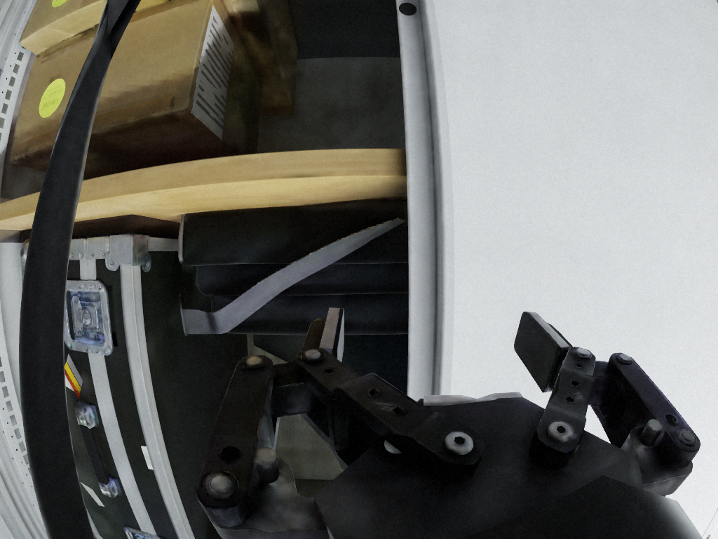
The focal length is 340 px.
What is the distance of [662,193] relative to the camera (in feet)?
0.733

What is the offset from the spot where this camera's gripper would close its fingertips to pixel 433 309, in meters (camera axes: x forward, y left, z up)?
(0.079, -0.020, -0.006)

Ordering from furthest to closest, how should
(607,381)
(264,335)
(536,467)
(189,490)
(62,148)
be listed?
(264,335)
(189,490)
(607,381)
(536,467)
(62,148)

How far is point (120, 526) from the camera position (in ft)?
1.217

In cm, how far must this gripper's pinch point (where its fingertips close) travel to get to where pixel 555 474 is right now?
10.9

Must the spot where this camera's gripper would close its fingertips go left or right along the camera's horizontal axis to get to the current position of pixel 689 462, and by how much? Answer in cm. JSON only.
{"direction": "right", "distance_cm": 5.9}

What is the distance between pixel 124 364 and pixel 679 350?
656mm

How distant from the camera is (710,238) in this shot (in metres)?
0.226

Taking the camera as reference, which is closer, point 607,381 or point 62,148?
point 62,148

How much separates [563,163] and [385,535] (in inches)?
10.52

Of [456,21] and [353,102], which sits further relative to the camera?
[353,102]

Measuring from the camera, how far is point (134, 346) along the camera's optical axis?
1.171 feet

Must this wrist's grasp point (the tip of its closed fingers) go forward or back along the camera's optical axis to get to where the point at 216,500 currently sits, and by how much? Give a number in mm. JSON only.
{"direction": "back", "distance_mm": 112}

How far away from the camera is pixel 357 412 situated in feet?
0.260

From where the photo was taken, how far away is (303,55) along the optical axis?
80.2 centimetres

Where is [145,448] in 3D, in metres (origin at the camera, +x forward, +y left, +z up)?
(0.364, 0.303, -0.254)

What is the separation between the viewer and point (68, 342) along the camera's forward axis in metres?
0.352

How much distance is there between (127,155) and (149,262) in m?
0.191

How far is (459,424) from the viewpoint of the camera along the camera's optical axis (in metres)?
0.068

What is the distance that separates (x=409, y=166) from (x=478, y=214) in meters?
0.062

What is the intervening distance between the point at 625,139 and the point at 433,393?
282mm

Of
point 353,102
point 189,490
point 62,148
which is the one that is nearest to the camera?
point 62,148

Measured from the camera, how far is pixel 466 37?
217 mm

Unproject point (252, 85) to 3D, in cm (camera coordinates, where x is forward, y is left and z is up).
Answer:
(53.3, 19.6, 33.7)

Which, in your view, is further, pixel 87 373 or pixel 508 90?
pixel 87 373

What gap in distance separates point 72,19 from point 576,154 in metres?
0.661

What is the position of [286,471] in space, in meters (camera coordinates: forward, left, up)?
(0.070, 0.017, -0.048)
